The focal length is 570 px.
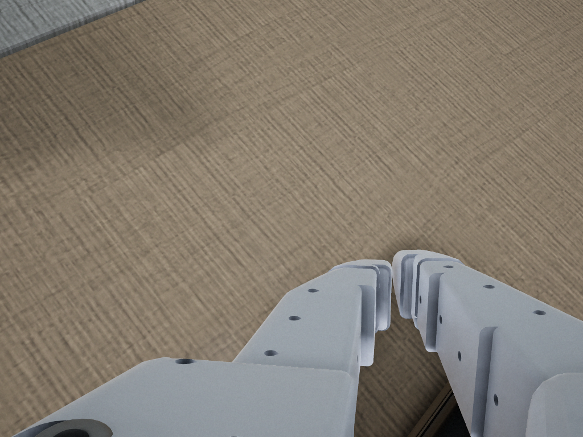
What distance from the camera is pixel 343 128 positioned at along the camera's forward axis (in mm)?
171

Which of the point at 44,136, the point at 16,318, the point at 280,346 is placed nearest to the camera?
the point at 280,346

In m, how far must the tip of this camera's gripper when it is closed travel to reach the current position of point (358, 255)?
0.044

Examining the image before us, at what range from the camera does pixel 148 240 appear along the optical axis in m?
0.142

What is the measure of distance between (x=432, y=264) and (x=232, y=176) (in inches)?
3.01

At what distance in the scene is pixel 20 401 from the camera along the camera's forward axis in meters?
0.120

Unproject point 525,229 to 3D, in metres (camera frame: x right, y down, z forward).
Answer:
(0.069, 0.003, 0.167)

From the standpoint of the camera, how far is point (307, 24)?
19.0 cm

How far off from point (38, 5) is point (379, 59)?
0.108 meters

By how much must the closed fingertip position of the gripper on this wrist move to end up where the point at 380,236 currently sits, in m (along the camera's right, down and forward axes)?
(0.018, -0.005, 0.046)

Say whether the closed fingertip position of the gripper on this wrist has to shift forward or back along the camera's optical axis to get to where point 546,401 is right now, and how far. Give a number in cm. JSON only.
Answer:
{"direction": "back", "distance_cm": 7.4}

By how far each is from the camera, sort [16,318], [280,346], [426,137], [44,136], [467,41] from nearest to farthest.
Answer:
[280,346], [16,318], [44,136], [426,137], [467,41]

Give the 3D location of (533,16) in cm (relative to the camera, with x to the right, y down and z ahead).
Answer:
(9.2, -7.7, 21.5)

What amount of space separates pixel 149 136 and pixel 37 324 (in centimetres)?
5.8

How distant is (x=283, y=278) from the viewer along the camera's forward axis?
0.144 meters

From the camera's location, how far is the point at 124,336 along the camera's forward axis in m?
0.130

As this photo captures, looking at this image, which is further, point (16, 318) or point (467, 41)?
point (467, 41)

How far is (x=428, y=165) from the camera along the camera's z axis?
171mm

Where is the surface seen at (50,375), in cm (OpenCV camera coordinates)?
(-5.2, 3.4, 12.3)

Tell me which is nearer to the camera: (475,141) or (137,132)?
(137,132)

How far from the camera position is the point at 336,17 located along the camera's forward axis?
0.194 m

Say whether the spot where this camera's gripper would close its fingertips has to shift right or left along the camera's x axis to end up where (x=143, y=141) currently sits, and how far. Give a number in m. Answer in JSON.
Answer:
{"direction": "left", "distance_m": 0.047}

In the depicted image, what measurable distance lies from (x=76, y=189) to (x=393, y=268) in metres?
0.085

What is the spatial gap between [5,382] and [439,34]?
0.171 metres

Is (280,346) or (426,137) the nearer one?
(280,346)

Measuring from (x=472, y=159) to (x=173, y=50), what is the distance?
3.86 inches

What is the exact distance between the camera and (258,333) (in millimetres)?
72
